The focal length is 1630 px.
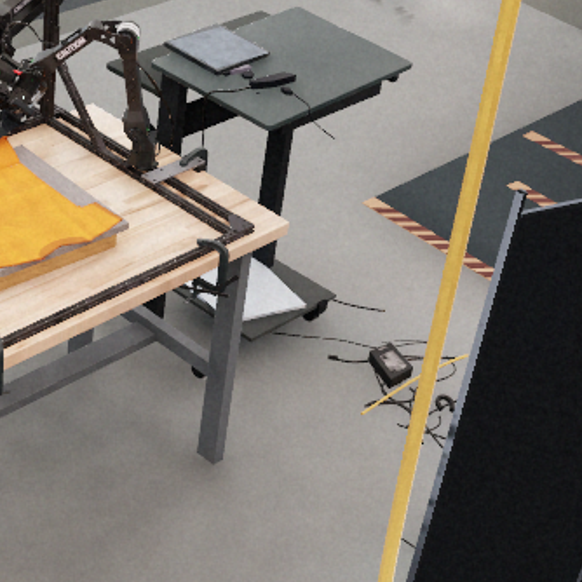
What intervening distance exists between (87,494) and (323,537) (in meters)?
0.665

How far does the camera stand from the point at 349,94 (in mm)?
4600

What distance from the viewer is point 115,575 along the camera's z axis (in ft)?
13.985

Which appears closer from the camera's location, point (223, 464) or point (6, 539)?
point (6, 539)

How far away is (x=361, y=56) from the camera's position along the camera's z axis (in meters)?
4.782

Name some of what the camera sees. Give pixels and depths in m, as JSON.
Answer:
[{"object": "polo shirt", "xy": [2, 206], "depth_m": 3.988}, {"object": "laptop", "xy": [218, 46], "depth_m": 4.680}]

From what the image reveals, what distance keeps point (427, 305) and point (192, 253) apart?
162.7 centimetres

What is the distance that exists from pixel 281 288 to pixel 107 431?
0.843m

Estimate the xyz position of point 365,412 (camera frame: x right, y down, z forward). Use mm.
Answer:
(225, 369, 4964)

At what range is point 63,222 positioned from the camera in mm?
3965

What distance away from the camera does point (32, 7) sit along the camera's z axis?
15.277 ft

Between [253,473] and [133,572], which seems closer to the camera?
[133,572]

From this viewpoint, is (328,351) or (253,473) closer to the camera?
(253,473)

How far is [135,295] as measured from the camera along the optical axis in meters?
3.893

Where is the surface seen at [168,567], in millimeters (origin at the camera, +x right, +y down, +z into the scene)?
(-327, 736, 4316)

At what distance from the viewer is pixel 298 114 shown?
14.590ft

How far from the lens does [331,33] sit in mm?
4883

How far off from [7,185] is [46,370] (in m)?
0.619
